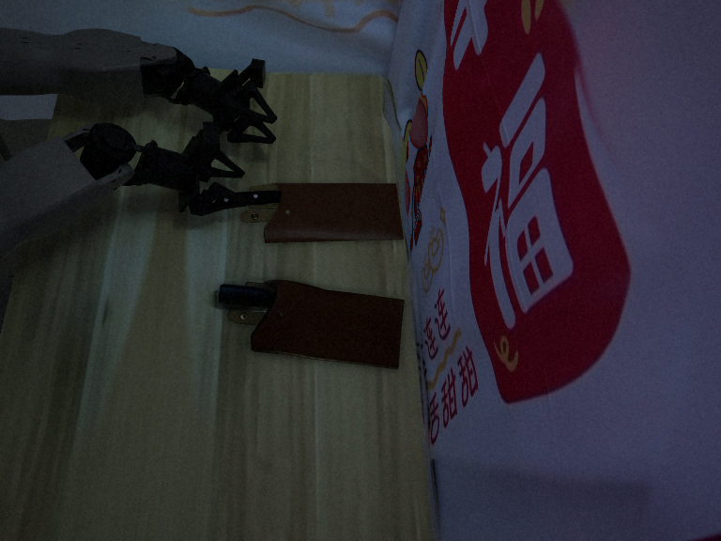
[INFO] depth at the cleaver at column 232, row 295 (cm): 98.1
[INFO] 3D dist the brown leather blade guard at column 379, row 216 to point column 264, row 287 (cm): 23.5
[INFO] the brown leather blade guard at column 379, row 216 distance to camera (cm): 111.2
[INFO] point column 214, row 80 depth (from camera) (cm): 108.7
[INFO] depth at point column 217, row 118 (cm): 108.8
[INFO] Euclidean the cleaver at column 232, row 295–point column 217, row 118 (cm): 31.1
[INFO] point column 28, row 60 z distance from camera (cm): 102.3
